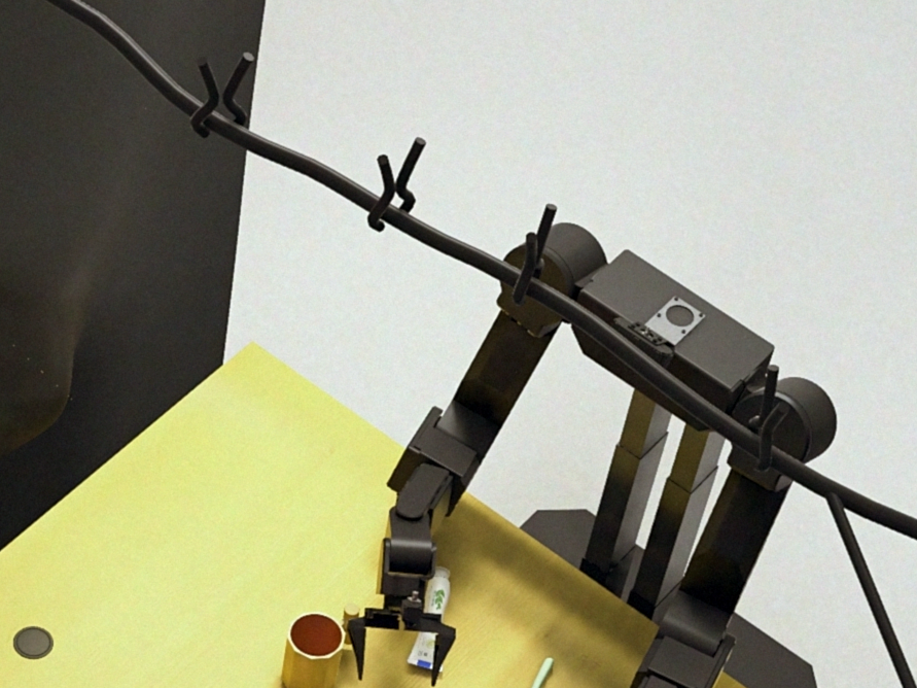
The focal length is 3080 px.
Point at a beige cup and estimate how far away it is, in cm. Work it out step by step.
Position in the image: (311, 662)
Edges: (287, 638), (341, 654)
Span in pixels = √((341 − 287)² + (654 − 638)²) = 56 px
Actual span ≈ 8.0 cm
Distance = focal length × actual span ÷ span in pixels = 3080 × 8.0 ÷ 56 = 440.0 cm
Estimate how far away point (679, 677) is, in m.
4.271
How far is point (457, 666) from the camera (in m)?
4.489
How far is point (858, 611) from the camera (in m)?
5.622
